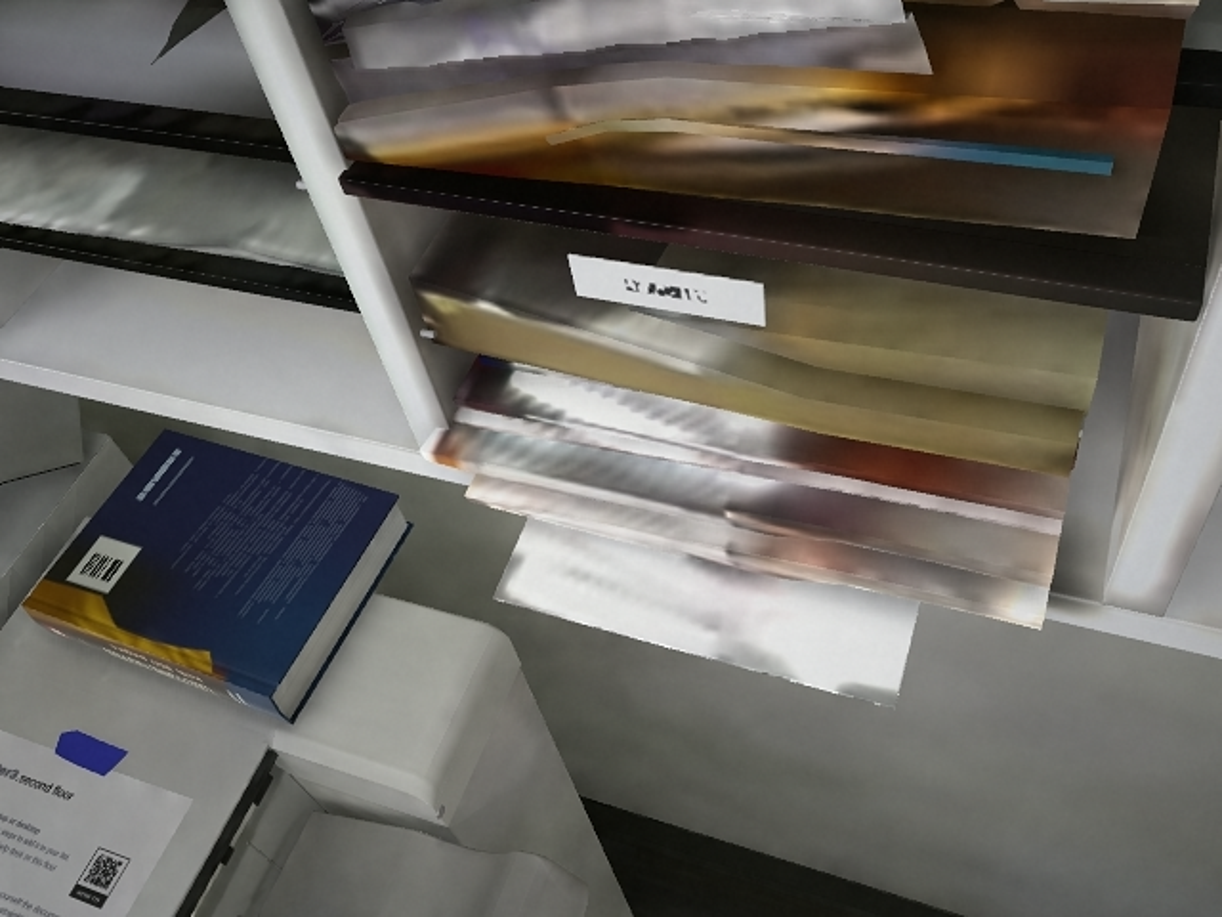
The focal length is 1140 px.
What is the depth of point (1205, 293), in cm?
26.4
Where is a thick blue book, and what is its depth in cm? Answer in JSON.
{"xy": [188, 598], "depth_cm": 85.5}
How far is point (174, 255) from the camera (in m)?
0.422
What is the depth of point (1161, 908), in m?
1.278
